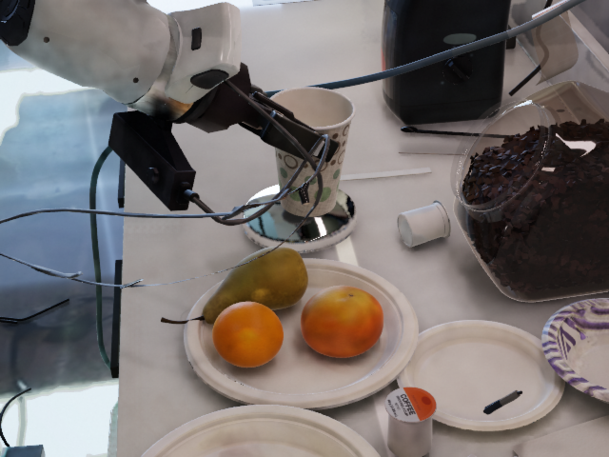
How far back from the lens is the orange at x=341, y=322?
38.0 in from the camera.
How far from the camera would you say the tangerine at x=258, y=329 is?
It's 37.7 in away.
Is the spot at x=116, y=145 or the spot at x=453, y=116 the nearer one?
It's the spot at x=116, y=145.
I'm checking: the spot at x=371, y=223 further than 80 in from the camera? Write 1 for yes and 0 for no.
0
